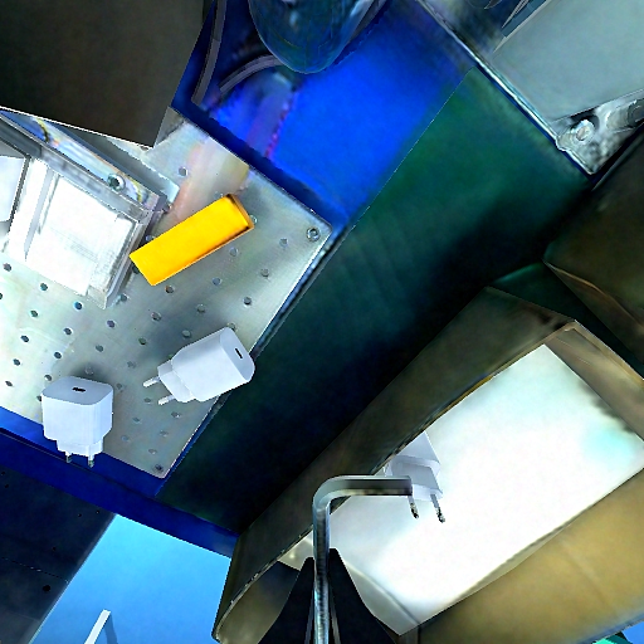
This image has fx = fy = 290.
Question: How far forward is the dark green strip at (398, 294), measured from the fingertips along where the gripper points? Use inches.
Answer: About 4.8 in, forward only.

Question: How far ahead of the fingertips is the boxy fixture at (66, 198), measured along the gripper's pointing direction? Use inches.
Answer: It's 3.3 in.

Question: Gripper needs to go left or right to reach the cardboard box at (457, 349)?
Answer: My answer: right.

Question: From fingertips to the cable at (203, 86), what's the distance? Use inches.
Answer: I estimate 9.7 in.

